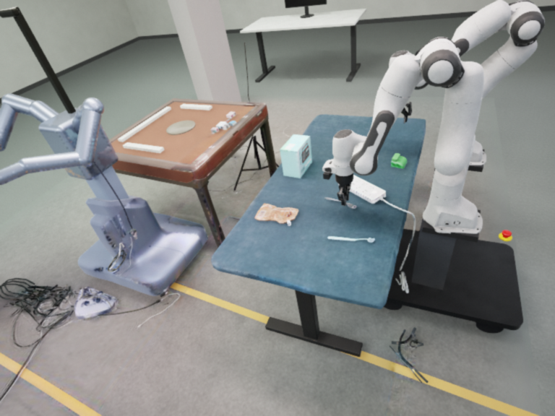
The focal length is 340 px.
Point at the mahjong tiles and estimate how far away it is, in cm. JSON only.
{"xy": [121, 138], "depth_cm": 249.5}
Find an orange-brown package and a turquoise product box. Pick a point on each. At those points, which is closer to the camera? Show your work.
Orange-brown package: pixel (275, 214), depth ≈ 161.6 cm
Turquoise product box: pixel (294, 162), depth ≈ 178.9 cm
Comparison: 161.6 < 178.9
Answer: orange-brown package
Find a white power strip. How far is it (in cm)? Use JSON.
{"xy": [365, 193], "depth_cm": 161.7}
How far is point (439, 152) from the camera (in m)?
1.163
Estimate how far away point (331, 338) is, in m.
1.824
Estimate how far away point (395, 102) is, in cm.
113.0
